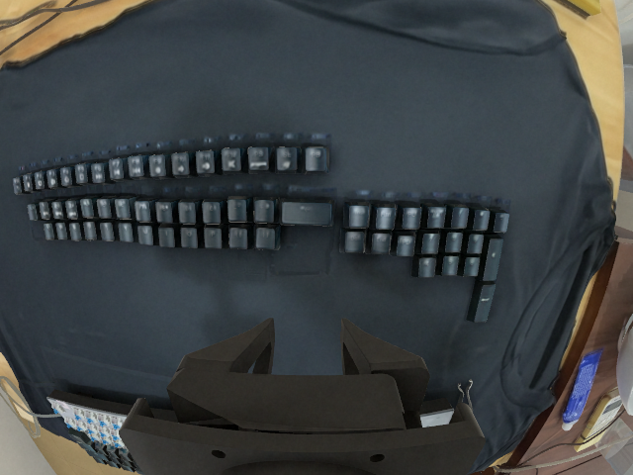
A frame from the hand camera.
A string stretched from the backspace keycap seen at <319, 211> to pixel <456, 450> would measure 16 cm.
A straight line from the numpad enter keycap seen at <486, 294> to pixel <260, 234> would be 18 cm long.
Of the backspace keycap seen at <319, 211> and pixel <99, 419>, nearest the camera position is the backspace keycap seen at <319, 211>.
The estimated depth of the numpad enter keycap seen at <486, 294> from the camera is 22 cm.
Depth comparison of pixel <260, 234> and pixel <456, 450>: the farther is pixel <260, 234>.
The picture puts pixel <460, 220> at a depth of 21 cm.
